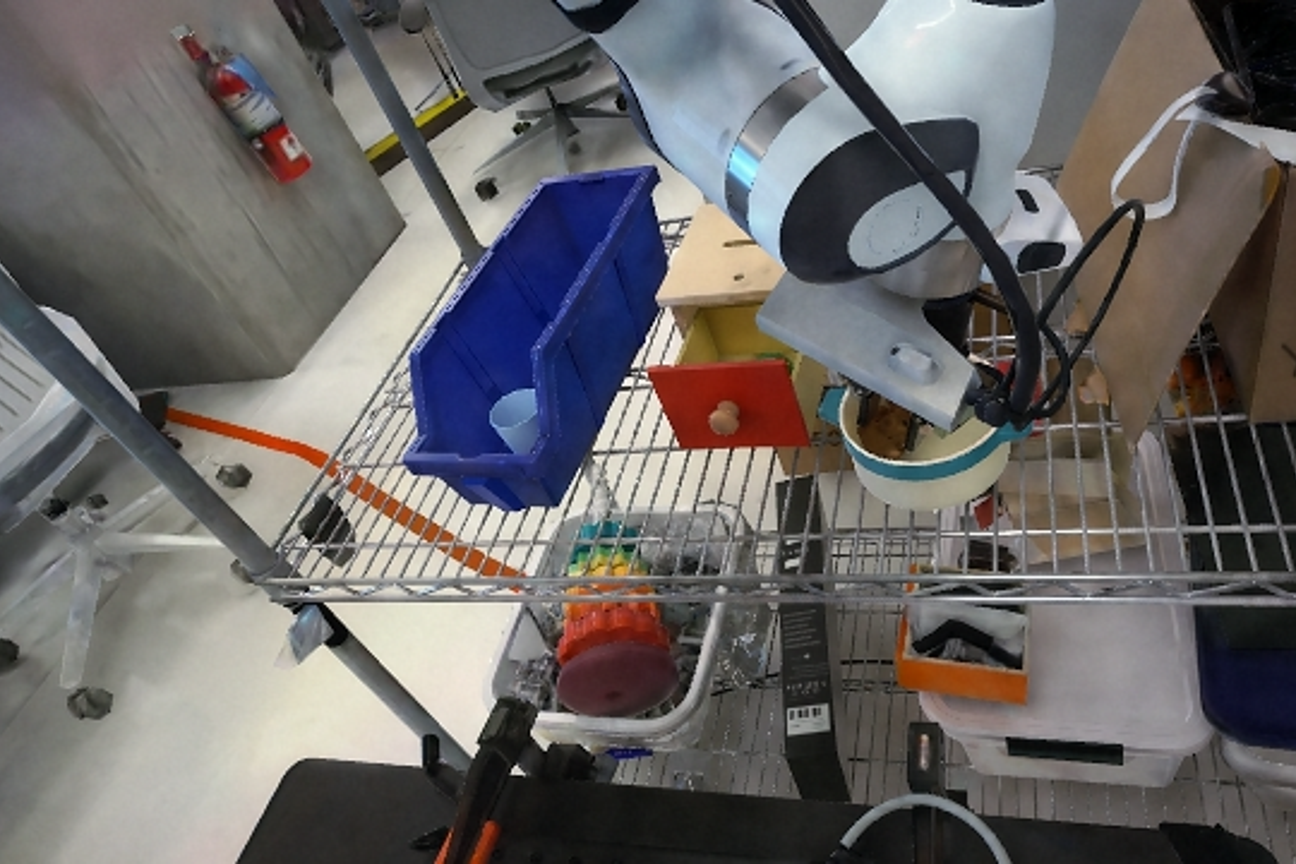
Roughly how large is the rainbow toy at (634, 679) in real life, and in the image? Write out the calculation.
Real size ≈ 15.0 cm
Edge pixels: (557, 679), (678, 679)
Size in pixels = 678 − 557 = 121 px
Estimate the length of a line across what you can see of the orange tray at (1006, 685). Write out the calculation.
Real size ≈ 15.2 cm
Edge pixels: (897, 649), (1029, 655)
Size in pixels = √((1029 − 897)² + (655 − 649)²) = 132 px
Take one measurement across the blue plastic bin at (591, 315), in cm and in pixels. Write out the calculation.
Real size ≈ 17.8 cm
Edge pixels: (460, 283), (631, 368)
Size in pixels = √((631 − 460)² + (368 − 283)²) = 191 px
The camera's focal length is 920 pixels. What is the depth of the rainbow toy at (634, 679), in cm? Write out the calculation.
Depth = focal length × real size / size in pixels = 920 × 15.0 / 121 = 114.0 cm
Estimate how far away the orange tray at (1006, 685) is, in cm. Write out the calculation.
Depth = focal length × real size / size in pixels = 920 × 15.2 / 132 = 105.9 cm
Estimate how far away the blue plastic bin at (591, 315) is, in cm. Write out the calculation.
Depth = focal length × real size / size in pixels = 920 × 17.8 / 191 = 85.7 cm
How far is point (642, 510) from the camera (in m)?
1.42
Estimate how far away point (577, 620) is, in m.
1.17
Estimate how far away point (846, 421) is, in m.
0.71
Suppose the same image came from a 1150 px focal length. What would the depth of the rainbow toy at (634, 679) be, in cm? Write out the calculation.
Depth = focal length × real size / size in pixels = 1150 × 15.0 / 121 = 142.6 cm
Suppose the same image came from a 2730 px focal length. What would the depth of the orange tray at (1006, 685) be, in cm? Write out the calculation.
Depth = focal length × real size / size in pixels = 2730 × 15.2 / 132 = 314.4 cm
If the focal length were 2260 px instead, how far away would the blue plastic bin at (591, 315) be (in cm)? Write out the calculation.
Depth = focal length × real size / size in pixels = 2260 × 17.8 / 191 = 210.6 cm
